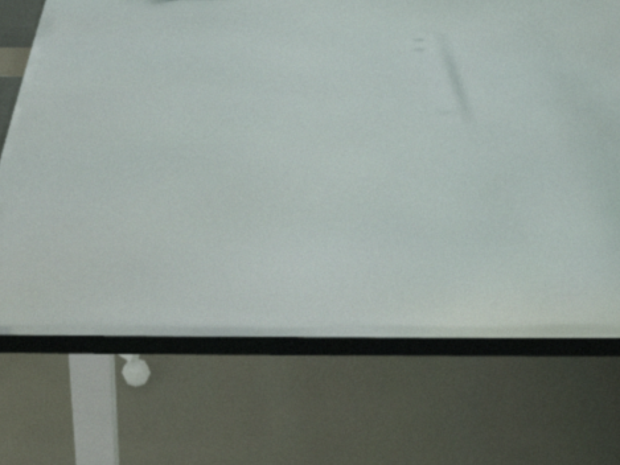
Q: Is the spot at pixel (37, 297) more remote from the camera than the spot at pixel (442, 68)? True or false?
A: false
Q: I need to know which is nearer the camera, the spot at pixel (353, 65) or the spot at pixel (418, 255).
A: spot at pixel (418, 255)
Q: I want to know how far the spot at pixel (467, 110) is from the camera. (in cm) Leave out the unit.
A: 182
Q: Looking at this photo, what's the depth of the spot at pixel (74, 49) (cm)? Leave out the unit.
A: 193
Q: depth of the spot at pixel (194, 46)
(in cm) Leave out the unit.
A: 195
